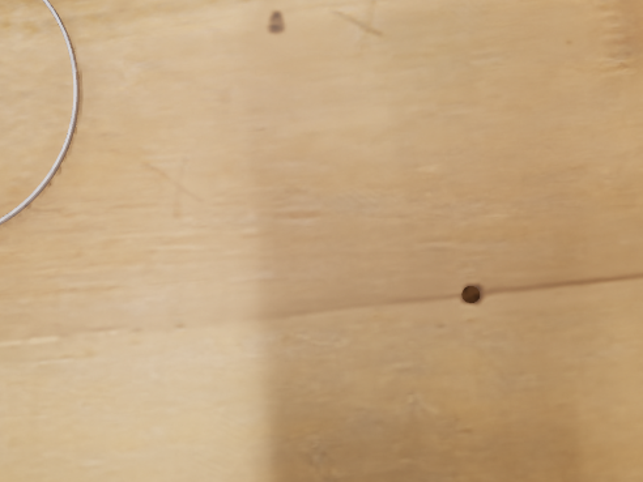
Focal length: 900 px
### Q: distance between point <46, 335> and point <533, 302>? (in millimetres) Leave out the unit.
126

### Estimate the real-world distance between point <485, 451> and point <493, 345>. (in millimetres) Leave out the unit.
27

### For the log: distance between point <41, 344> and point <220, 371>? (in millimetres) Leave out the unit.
47

